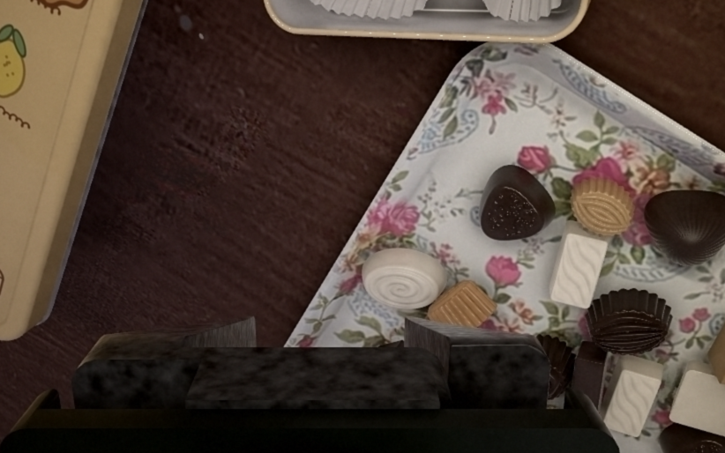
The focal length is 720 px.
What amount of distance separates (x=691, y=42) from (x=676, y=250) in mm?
79

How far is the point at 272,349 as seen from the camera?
0.452 feet

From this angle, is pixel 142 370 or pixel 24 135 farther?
pixel 24 135

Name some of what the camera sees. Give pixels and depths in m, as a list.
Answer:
- dark shell-shaped chocolate (682, 240): 0.275 m
- white bar chocolate (584, 272): 0.301 m
- white rectangular chocolate (634, 382): 0.313 m
- dark oval chocolate (649, 325): 0.296 m

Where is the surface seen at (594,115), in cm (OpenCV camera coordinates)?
(9.2, -4.4, 28.8)

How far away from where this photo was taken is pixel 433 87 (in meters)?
0.310

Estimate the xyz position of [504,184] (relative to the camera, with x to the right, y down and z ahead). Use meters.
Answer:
(0.058, -0.017, 0.296)

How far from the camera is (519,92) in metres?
0.295

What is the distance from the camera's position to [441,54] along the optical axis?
0.995 ft

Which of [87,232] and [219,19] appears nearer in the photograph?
[219,19]

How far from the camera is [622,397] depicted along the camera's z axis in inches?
12.50

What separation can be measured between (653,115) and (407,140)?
0.103 meters

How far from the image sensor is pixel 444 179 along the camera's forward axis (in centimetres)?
31.9

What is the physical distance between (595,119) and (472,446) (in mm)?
204

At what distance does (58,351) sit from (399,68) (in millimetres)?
287

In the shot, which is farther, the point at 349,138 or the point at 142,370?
the point at 349,138

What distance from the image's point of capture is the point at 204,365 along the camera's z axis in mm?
132

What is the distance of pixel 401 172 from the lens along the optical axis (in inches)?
12.32
